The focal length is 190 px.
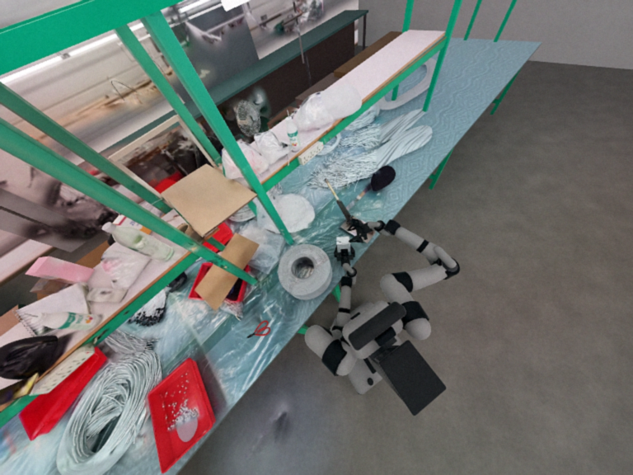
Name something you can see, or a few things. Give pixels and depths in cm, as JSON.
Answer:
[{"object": "large bag", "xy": [315, 117], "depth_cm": 100.5}, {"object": "red tray", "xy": [161, 409], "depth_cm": 95.1}, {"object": "white bag", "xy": [265, 141], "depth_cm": 92.3}, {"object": "cardboard sheet", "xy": [201, 209], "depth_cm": 80.3}, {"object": "large white cable hank", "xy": [112, 389], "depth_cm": 103.2}]

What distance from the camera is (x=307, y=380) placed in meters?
1.525

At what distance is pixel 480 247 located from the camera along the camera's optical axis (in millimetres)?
1814

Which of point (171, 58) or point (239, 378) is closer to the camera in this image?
point (171, 58)

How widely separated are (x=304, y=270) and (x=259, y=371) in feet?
1.908

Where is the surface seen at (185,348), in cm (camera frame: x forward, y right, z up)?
(109.3, -77.3, -65.2)

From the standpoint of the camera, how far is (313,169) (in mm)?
1674

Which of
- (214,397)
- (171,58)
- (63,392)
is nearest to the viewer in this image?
(171,58)

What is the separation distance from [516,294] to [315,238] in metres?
1.787

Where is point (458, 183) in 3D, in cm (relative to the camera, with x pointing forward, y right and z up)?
(222.4, 170.0, 64.6)

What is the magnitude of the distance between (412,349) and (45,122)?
126.0 centimetres

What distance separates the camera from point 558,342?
1.384 metres

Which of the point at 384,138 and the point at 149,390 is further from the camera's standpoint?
the point at 384,138

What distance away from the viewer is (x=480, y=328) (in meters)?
1.503

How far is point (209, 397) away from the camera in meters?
0.954

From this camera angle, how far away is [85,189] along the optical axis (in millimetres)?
456

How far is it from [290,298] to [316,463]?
1.213m

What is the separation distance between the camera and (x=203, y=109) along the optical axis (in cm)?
55.2
